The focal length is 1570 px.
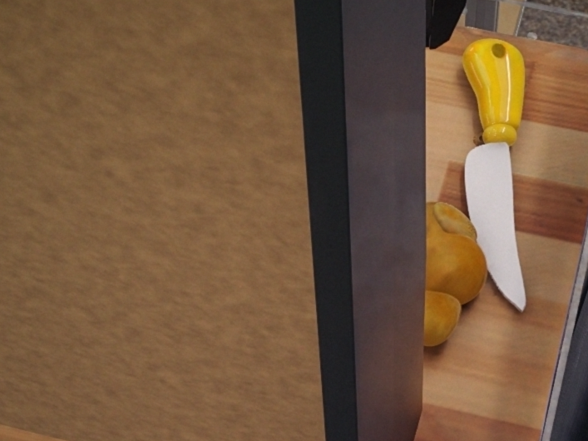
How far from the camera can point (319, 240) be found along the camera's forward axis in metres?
0.370

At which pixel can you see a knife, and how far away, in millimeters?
(498, 77), 704 millimeters

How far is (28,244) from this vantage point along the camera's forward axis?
503mm

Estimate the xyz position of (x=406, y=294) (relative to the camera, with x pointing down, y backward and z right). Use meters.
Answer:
(0.023, -0.493, 0.035)

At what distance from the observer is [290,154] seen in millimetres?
420

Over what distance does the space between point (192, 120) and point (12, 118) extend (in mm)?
57

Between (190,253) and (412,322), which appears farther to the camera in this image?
(412,322)

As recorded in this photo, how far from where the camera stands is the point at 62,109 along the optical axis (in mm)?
433

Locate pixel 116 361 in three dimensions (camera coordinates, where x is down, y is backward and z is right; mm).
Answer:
(50, -558, -63)

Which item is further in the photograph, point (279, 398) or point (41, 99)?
point (279, 398)

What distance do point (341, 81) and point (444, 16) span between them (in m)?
0.341

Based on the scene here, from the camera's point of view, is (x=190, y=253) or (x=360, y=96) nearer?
(x=360, y=96)

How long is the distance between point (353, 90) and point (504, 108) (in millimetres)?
377

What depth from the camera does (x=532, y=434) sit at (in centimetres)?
62.3

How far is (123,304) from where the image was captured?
52.0 centimetres

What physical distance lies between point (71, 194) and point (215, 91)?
0.083 metres

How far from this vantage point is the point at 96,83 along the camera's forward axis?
1.372 ft

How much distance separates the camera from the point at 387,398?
505 mm
